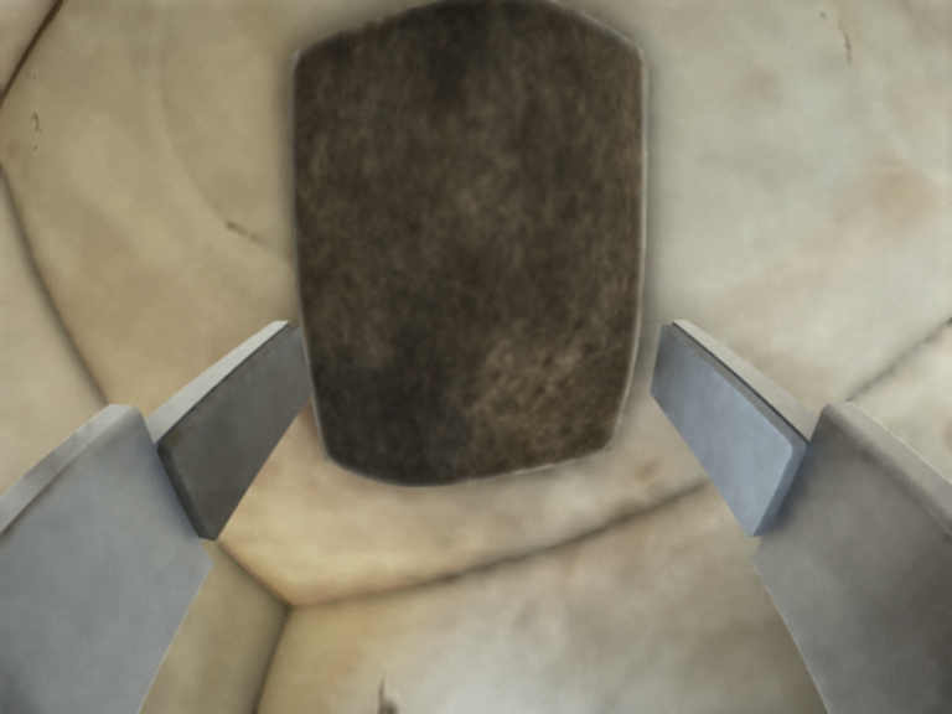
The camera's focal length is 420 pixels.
Relative to the gripper's current aim, how far over and up or down is the dark brown curved sheet at (498, 151)? 0.4 centimetres right, 4.4 centimetres up.
Which is closer to the manipulator's fingertips, the surface at (439, 136) or the surface at (171, 20)? The surface at (439, 136).
What is the current distance between the fingertips and the surface at (352, 581)? 14.7 centimetres.
would 2 centimetres of forward travel leave the gripper short of the dark brown curved sheet at (498, 151) Nope.
